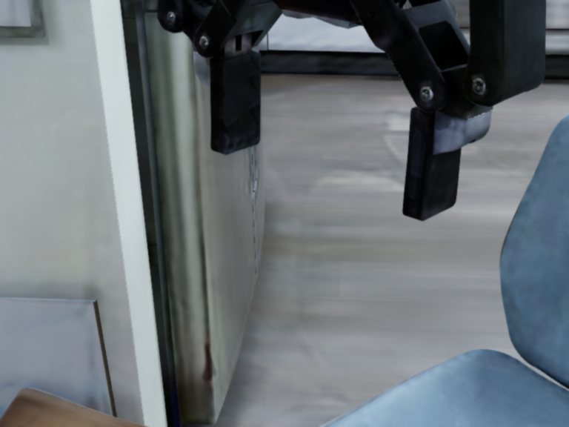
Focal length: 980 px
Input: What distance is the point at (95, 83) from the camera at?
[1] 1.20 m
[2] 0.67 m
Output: 1
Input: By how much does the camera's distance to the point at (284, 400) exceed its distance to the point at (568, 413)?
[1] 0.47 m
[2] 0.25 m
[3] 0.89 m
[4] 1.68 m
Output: 3
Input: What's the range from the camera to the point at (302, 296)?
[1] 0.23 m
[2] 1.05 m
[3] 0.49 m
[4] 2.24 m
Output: 4
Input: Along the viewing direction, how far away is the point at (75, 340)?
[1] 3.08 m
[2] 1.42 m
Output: 2
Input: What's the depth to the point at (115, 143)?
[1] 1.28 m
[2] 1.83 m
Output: 1
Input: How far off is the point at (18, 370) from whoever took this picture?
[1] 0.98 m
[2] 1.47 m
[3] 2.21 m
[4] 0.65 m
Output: 2
